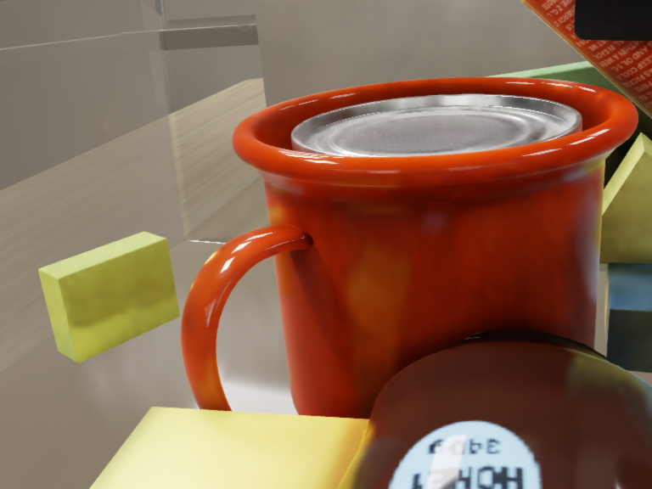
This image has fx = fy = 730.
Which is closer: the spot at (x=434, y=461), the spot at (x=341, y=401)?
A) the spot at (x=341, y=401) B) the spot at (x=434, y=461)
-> B
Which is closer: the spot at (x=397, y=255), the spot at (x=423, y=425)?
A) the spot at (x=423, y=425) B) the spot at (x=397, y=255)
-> A
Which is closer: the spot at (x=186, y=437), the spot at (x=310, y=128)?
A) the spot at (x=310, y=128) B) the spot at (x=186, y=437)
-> B
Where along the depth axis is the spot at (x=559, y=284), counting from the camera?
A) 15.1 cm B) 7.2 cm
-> A
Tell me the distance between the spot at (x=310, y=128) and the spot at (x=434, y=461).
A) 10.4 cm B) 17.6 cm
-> A
